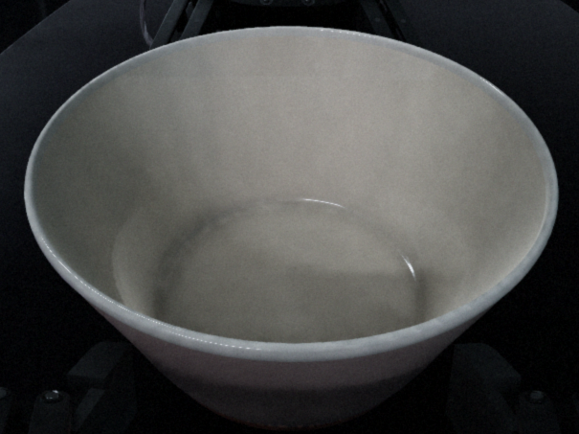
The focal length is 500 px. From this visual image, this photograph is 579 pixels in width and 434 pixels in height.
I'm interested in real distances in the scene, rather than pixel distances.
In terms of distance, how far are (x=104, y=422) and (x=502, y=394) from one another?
78 millimetres

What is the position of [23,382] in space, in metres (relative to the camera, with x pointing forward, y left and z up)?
(0.151, 0.091, -0.058)

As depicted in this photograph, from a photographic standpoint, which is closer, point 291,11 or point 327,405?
point 327,405

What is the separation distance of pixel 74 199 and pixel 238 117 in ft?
0.24

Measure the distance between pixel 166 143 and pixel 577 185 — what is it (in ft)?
0.68

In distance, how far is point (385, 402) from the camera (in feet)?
0.49

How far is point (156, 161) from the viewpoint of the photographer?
0.17 meters

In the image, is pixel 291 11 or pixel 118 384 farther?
pixel 291 11

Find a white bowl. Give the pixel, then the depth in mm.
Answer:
(348, 207), 192 mm

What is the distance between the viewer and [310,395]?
96 mm

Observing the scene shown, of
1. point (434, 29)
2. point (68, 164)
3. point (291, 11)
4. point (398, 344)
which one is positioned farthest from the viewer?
point (434, 29)

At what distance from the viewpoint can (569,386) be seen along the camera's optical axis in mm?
150

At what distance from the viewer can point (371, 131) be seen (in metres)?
0.18

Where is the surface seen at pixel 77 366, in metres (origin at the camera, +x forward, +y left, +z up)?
(0.095, 0.044, -0.031)

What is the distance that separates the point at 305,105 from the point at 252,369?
0.12 m

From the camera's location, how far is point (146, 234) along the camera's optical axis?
164mm

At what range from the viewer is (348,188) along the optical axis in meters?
0.19

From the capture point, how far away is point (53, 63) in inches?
14.05
